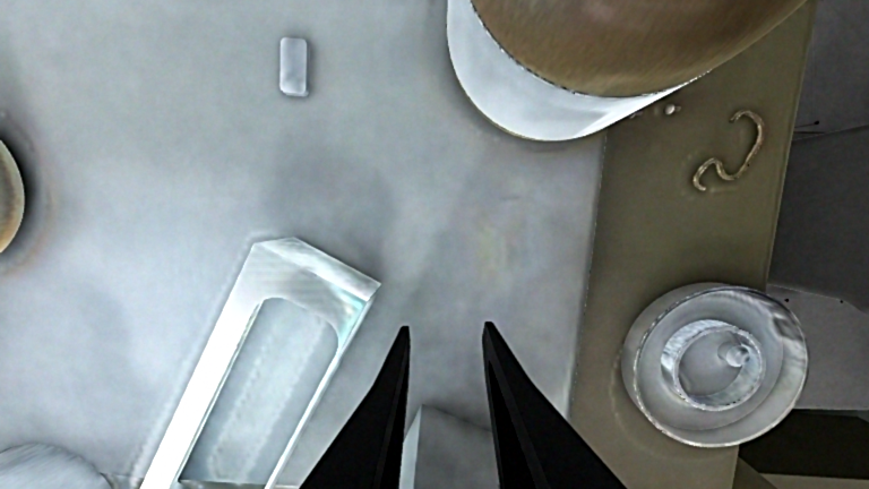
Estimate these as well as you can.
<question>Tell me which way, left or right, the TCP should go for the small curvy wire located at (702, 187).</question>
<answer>Right, that's it.</answer>
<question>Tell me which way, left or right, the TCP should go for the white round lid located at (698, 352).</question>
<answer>Right, that's it.</answer>
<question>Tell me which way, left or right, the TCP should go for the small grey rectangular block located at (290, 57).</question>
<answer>Left, that's it.</answer>
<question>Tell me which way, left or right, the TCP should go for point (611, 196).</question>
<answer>Right, that's it.</answer>
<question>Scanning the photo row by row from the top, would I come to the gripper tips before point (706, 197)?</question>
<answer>No.</answer>
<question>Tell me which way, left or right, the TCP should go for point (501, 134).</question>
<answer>Right, that's it.</answer>
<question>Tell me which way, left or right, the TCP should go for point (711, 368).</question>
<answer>Right, that's it.</answer>
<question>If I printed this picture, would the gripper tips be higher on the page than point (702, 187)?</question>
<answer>No.</answer>
